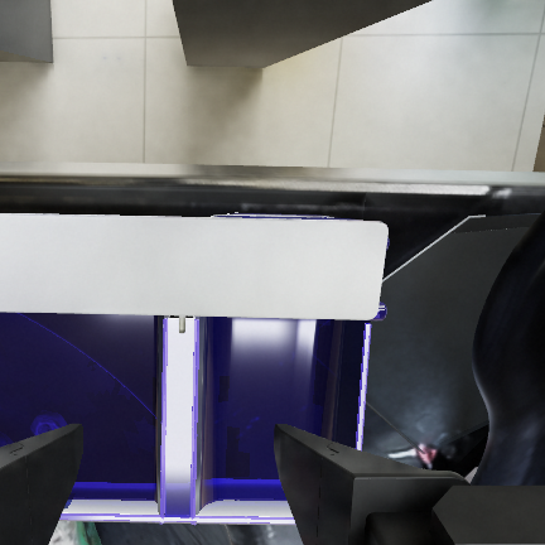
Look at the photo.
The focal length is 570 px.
Query: how far ahead of the gripper tips is the spot at <0, 309> along its axis
[centimetres]
Result: around 1.1 cm
Query: Which horizontal and vertical shift centers the end effector on the spot at <292, 183>? [centimetres]
Result: 4.4 cm to the right, 8.5 cm up
Query: How do I reposition the tool tip sideways and up or down so it's aimed at the spot at <0, 309>? [centimetres]
Result: 6.4 cm to the left, 4.3 cm up
